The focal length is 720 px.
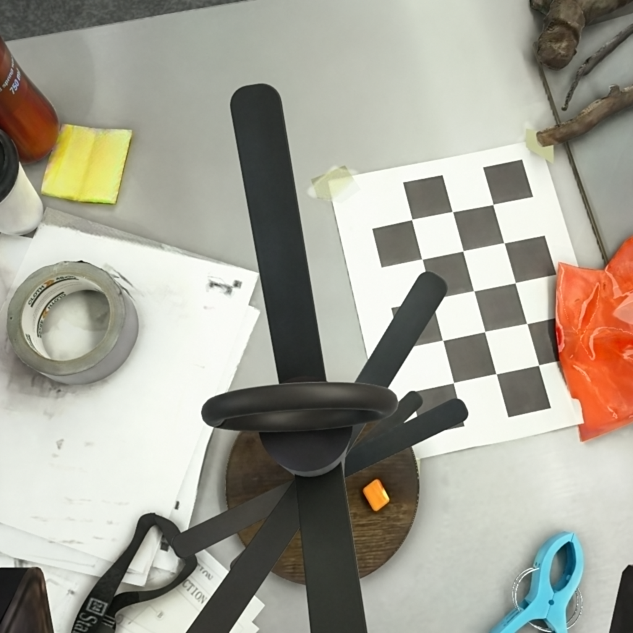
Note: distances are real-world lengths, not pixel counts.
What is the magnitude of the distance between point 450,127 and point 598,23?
19.3 cm

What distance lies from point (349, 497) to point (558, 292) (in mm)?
268

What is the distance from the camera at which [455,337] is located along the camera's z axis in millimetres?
672

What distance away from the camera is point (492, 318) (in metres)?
0.68

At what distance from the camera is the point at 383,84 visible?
28.93 inches

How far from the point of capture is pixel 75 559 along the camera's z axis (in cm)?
62.1

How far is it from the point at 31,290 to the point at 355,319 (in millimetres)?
289

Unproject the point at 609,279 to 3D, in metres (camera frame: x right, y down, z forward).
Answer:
(0.273, -0.034, 0.675)

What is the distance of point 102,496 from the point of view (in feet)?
2.08

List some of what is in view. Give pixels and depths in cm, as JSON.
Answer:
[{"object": "paper sheet", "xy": [42, 547], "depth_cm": 62.3}, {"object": "black hanger stand", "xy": [315, 500], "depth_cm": 16.7}, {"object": "brown stick", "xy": [571, 127], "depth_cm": 69.2}, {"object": "blue clamp", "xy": [540, 594], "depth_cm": 60.0}, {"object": "yellow sticky note", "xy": [74, 162], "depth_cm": 71.0}]

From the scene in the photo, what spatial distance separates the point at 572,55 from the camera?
2.326ft

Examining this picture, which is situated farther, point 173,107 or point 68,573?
point 173,107

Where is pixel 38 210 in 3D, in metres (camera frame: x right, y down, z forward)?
(-0.263, -0.100, 0.683)

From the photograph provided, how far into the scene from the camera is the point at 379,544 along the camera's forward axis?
615 mm

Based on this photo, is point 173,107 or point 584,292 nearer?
point 584,292

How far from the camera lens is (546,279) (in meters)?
0.69

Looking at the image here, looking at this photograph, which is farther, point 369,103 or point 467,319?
point 369,103

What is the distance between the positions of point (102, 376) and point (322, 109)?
13.31 inches
